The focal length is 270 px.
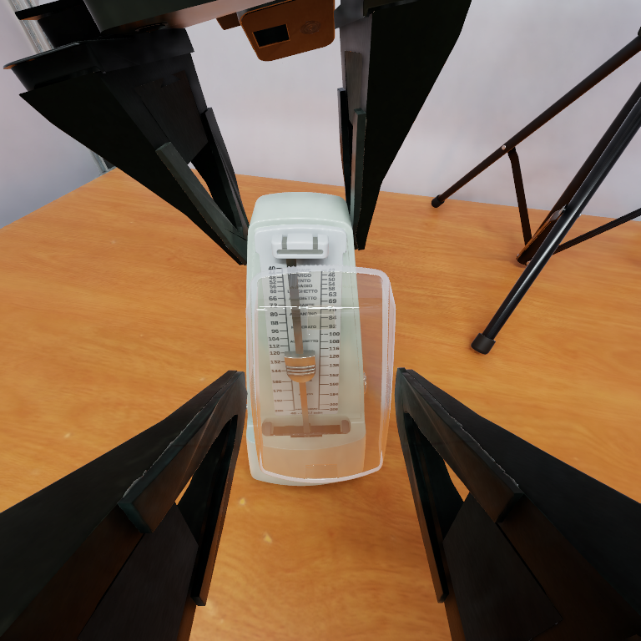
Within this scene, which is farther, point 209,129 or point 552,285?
point 552,285

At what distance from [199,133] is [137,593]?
126mm

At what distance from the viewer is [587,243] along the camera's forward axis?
0.459 metres

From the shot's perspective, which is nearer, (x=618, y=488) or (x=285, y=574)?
(x=285, y=574)

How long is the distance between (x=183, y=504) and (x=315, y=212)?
0.329 ft

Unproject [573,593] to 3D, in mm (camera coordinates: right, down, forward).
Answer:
(32, 35, 34)

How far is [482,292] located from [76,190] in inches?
29.95

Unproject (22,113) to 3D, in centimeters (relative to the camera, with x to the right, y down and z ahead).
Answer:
(-55.5, -38.7, 50.1)

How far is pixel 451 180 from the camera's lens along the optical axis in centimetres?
54.1

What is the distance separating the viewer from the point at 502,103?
1.456ft

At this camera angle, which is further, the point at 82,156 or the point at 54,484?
the point at 82,156

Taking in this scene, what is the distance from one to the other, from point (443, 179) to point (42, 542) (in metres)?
0.662

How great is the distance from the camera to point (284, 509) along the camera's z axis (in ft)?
0.662

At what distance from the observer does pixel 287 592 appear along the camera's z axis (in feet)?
0.568

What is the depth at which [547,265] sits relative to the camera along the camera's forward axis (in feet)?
1.355

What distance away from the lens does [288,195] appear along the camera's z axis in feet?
0.352

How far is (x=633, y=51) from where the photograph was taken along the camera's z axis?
25.3cm
